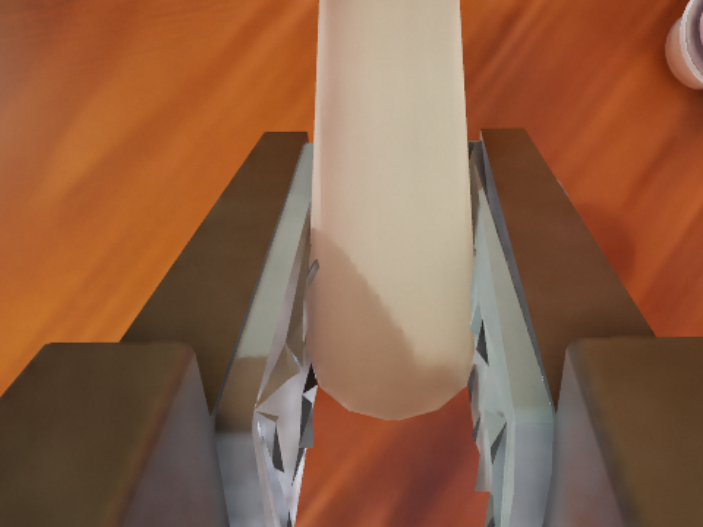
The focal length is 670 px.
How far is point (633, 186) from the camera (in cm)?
25.9
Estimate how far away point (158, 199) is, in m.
0.24
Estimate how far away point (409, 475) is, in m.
0.26
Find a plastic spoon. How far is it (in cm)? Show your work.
Position in the image: (375, 82)
Opposite edges: (312, 210), (471, 210)
Size in the image = 471 - 312 = 159 px
Real size ≈ 1.3 cm
Distance from the camera = focal length × real size / size in the image = 670 × 1.3 / 159 = 5.5 cm
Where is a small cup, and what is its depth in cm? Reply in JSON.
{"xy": [693, 69], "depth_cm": 23.5}
